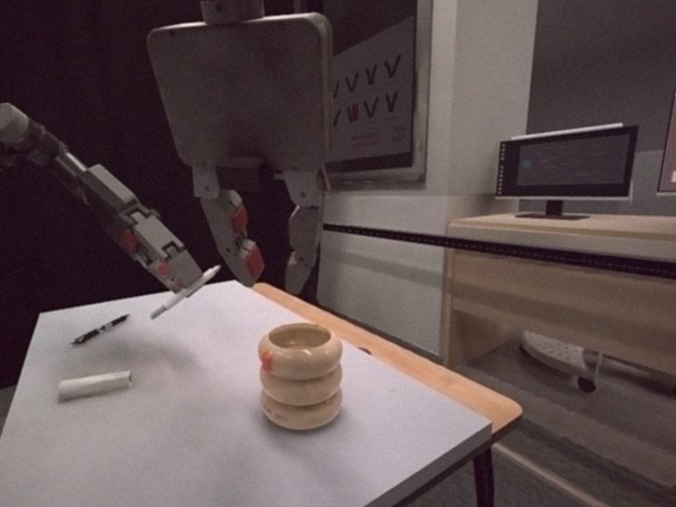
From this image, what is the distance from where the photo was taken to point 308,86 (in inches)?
10.26

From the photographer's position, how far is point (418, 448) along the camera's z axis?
0.385 meters

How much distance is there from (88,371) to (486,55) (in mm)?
1874

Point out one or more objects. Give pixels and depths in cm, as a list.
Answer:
- cream pen holder cup [308,386]: 38.5 cm
- white marker pen [178,297]: 50.0 cm
- white glue stick [91,385]: 44.1 cm

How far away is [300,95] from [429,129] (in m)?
1.500

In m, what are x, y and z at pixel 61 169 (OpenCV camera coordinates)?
(-0.501, -0.152, 0.567)

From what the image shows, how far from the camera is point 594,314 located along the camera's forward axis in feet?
4.263

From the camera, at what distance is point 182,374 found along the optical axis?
506mm

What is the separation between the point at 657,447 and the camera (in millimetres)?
1327

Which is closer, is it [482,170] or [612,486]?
[612,486]

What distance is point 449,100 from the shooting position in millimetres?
1544

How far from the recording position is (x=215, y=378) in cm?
50.1

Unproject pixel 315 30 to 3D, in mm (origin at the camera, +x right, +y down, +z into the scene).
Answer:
(-17, -153, 238)

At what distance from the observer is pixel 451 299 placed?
1.698m

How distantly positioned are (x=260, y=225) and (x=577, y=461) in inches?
70.25

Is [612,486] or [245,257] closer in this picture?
[245,257]

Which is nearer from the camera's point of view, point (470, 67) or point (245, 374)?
point (245, 374)

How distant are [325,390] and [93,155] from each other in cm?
173.2
